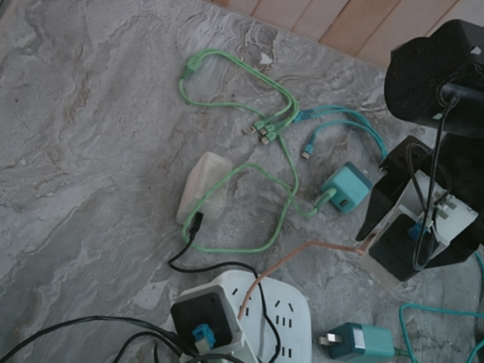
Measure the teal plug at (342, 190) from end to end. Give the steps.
Real size ≈ 5.0 cm
Opposite edges: (332, 202), (361, 172)
Apparent size = sqrt((361 - 332)^2 + (202 - 172)^2) = 42 px
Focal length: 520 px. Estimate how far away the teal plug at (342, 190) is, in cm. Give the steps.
Distance from the camera = focal length * real size / apparent size = 520 * 5.0 / 42 = 61.9 cm
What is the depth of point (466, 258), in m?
0.402
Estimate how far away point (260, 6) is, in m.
0.800
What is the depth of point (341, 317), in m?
0.517
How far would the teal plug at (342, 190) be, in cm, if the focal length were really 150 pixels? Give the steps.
Distance from the camera = focal length * real size / apparent size = 150 * 5.0 / 42 = 17.9 cm
